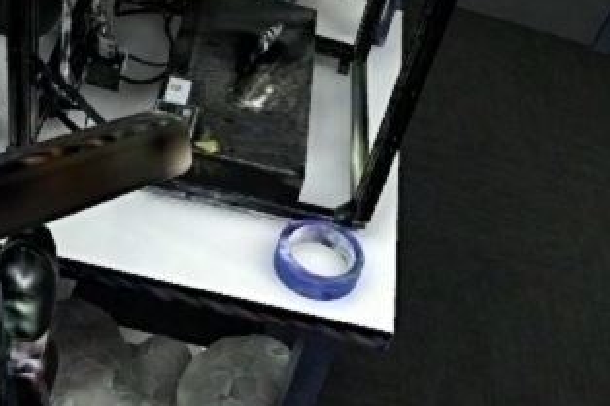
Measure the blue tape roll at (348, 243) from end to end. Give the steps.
Physical size ≈ 9.9 cm
Endpoints: (276, 245), (361, 274)
Size in the image = sqrt((361 - 276)^2 + (274 - 245)^2) = 90 px
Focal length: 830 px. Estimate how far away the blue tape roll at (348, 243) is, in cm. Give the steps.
Distance = focal length * physical size / size in the image = 830 * 9.9 / 90 = 91.3 cm
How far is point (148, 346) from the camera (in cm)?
118.4
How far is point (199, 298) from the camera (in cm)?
88.6
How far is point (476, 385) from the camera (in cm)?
210.0
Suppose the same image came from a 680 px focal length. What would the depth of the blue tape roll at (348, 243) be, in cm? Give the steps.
Distance = focal length * physical size / size in the image = 680 * 9.9 / 90 = 74.8 cm
